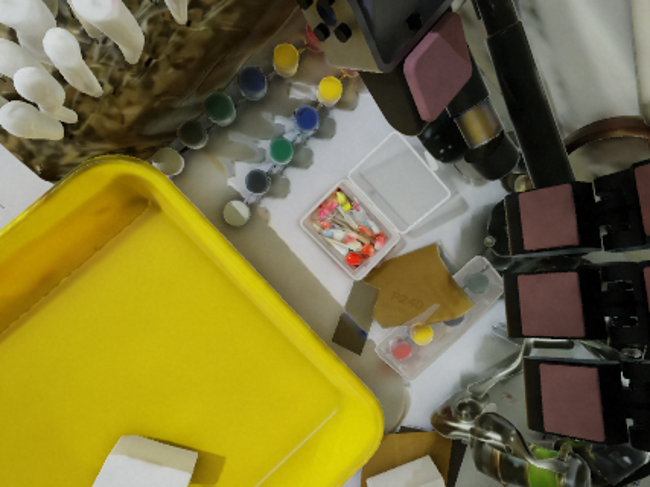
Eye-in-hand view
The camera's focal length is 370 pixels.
Which of the small floats at 344,219 or the white float at 43,93 is the shorter distance from the camera? Tell me briefly. Answer: the white float
Which of the clear plastic container at 413,353 or point 545,212 is the shorter distance from the camera? Tell me briefly. Answer: point 545,212
Which of the brown sandpaper scrap at 430,282 or point 525,204 is the shorter distance from the camera? Tell me briefly. Answer: point 525,204
Which of point 608,244 or point 54,277 is the shorter distance from the camera? Tell me briefly. Answer: point 608,244
Distance of point 293,449 from the lens? Tell me briefly. Answer: Estimated at 320 mm.
the depth at point 258,378? Tell me briefly. Answer: Roughly 311 mm from the viewpoint.
Between the clear plastic container at 413,353 and the white float at 43,93, how far is it? Tell me briefly. Answer: 290 mm or so.
